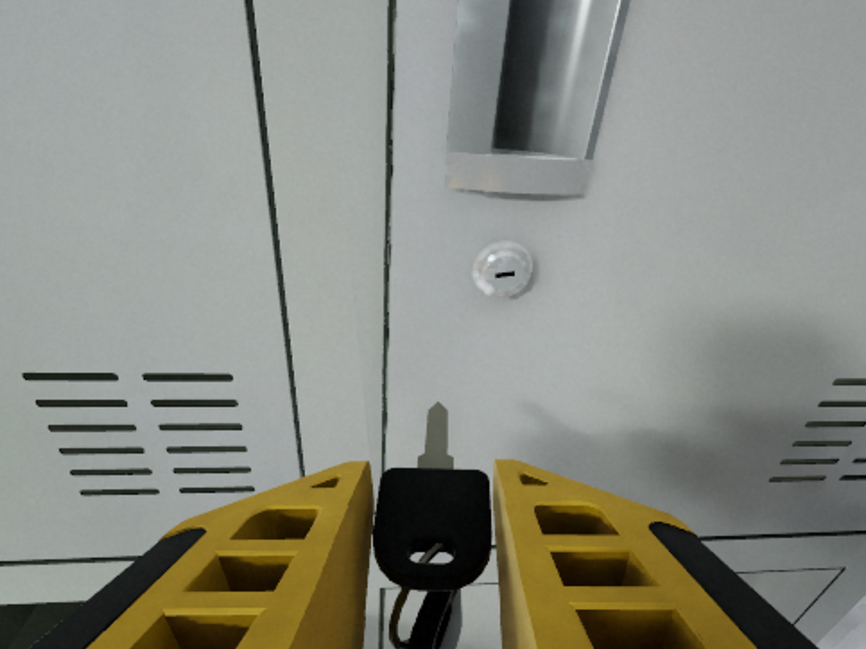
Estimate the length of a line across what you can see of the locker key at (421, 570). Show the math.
Real size ≈ 1.8 cm
Edge pixels: (380, 570), (483, 570)
Size in the image = 483 - 380 = 103 px
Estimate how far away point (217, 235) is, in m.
0.124
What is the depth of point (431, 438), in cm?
10.4
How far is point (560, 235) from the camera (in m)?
0.132
